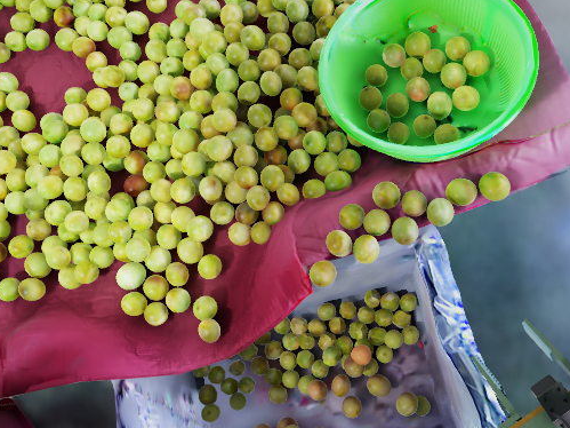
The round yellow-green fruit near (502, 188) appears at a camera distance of thirty inches.
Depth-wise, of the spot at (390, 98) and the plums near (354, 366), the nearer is the spot at (390, 98).
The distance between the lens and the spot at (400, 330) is forty-three inches.
